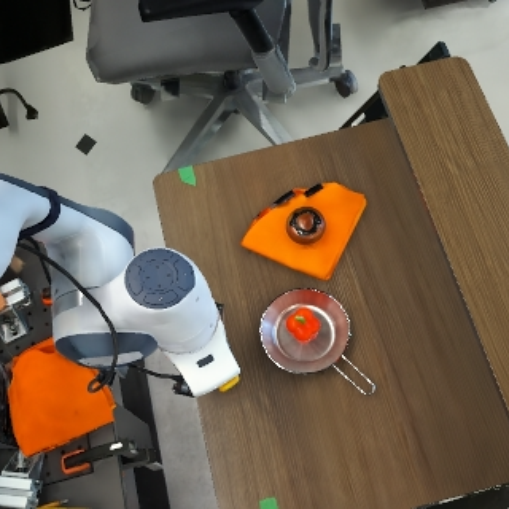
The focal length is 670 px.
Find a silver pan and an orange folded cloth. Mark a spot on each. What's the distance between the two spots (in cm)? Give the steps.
Silver pan: pixel (328, 317), depth ~ 104.0 cm
Orange folded cloth: pixel (331, 202), depth ~ 110.6 cm
Difference across the image ~ 18.5 cm
Depth difference = 110.6 - 104.0 = 6.6 cm
Straight-line distance = sqrt(difference across the image**2 + depth difference**2) = sqrt(18.5**2 + 6.6**2) = 19.6 cm
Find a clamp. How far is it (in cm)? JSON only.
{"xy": [147, 455], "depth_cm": 102.0}
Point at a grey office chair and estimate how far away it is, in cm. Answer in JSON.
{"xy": [233, 43], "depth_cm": 162.1}
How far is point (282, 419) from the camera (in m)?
0.984
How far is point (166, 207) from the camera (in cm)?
114.4
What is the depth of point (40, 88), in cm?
217.1
